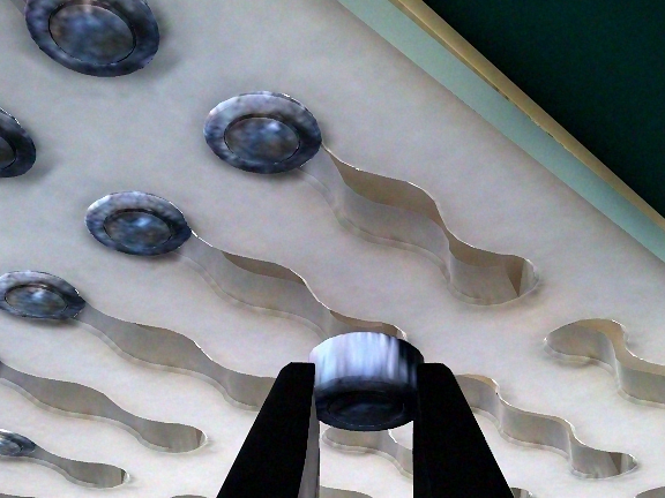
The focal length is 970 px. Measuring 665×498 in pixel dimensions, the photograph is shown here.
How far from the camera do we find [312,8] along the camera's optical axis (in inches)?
3.45

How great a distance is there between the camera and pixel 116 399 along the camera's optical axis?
0.151m

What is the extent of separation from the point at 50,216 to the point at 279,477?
0.162 feet

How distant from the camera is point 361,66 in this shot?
3.67 inches

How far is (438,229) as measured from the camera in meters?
0.122

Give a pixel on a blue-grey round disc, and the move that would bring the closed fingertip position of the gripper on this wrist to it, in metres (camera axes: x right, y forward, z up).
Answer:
(261,135), offset (-0.011, -0.004, 0.028)

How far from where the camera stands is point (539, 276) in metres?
0.121

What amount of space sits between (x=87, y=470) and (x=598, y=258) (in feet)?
0.352

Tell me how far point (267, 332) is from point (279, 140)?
0.132ft

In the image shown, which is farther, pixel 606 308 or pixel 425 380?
pixel 606 308

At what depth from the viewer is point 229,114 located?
9.9cm

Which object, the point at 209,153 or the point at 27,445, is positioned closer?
the point at 209,153

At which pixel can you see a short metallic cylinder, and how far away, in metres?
(353, 366), 0.095 metres

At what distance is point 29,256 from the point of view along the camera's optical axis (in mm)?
120

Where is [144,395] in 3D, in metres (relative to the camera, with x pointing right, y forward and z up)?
(-0.029, 0.150, -0.023)

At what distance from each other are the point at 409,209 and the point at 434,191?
0.012 meters

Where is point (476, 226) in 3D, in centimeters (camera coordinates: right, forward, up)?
(1.7, 11.3, 0.3)

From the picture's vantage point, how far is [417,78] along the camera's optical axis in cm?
9.4

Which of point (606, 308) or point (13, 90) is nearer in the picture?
point (13, 90)
